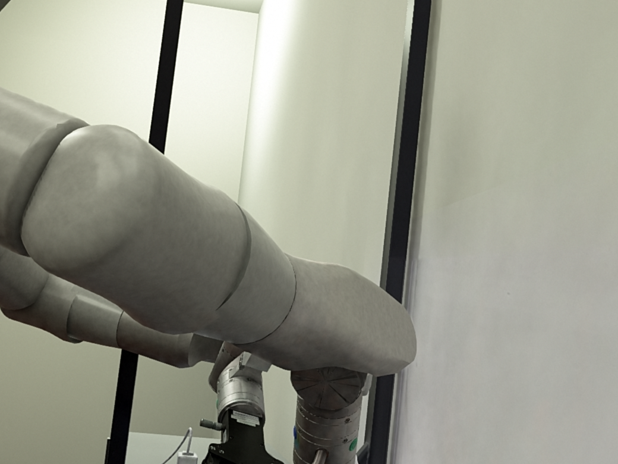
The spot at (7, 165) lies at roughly 49 cm from the camera.
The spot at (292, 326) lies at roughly 64 cm from the camera.
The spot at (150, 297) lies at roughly 52 cm from the camera.
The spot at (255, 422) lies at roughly 109 cm from the camera.
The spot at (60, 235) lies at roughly 48 cm from the camera.
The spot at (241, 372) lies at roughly 113 cm from the camera.
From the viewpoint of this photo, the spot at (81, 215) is 48 cm away.
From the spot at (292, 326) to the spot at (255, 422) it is 47 cm.
